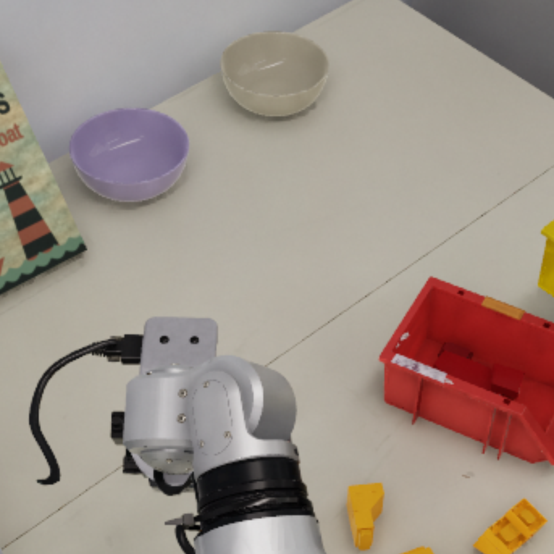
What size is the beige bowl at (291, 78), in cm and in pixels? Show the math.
Physical size: about 13.1 cm
Edges: (221, 73), (327, 73)
Size in the image = 327 - 221 = 106 px
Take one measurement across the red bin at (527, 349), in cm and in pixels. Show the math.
Physical size: about 13.2 cm
Edges: (460, 434), (513, 307)
Size in the image = sqrt((513 - 460)^2 + (434 - 307)^2) = 138 px
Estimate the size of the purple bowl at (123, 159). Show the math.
Physical size: about 13.0 cm
Edges: (69, 155), (187, 155)
Size in the image = 187 - 69 = 118 px
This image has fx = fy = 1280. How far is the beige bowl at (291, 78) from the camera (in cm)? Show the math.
Distance = focal length * physical size / size in the image = 1280 * 13.1 / 106 = 158.2 cm
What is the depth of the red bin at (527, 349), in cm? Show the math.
Distance = focal length * physical size / size in the image = 1280 * 13.2 / 138 = 122.4 cm
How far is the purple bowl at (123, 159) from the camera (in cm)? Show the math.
Distance = focal length * physical size / size in the image = 1280 * 13.0 / 118 = 141.0 cm
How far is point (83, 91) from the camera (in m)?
1.476
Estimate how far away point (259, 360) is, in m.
1.271
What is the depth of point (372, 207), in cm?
143.5
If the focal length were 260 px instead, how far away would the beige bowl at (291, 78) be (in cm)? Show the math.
Distance = focal length * physical size / size in the image = 260 * 13.1 / 106 = 32.1 cm
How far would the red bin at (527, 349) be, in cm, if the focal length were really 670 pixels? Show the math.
Distance = focal length * physical size / size in the image = 670 * 13.2 / 138 = 64.1 cm
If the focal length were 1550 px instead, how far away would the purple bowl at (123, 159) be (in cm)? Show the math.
Distance = focal length * physical size / size in the image = 1550 * 13.0 / 118 = 170.8 cm
